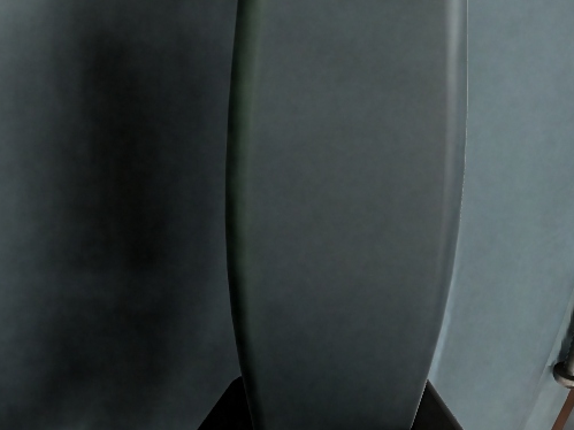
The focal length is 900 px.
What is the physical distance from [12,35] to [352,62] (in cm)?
3.7

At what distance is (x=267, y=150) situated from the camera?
0.237ft

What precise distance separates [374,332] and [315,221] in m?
0.014

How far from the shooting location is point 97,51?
94 millimetres

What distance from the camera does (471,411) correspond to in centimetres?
18.7

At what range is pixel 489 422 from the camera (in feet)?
0.640

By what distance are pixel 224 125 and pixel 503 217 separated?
0.069m

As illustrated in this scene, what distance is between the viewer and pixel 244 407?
10.3cm

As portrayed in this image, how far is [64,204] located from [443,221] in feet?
0.146

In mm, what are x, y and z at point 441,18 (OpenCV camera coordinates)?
(11, -14, 67)

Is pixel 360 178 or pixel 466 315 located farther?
pixel 466 315

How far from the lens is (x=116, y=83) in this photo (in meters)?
0.097

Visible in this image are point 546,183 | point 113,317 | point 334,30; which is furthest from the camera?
point 546,183

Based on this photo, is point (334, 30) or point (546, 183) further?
point (546, 183)

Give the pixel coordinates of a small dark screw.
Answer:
(565,375)

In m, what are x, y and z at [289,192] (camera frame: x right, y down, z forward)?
(0.000, -0.002, 0.074)

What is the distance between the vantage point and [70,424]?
0.115 meters

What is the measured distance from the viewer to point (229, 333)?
4.97 inches
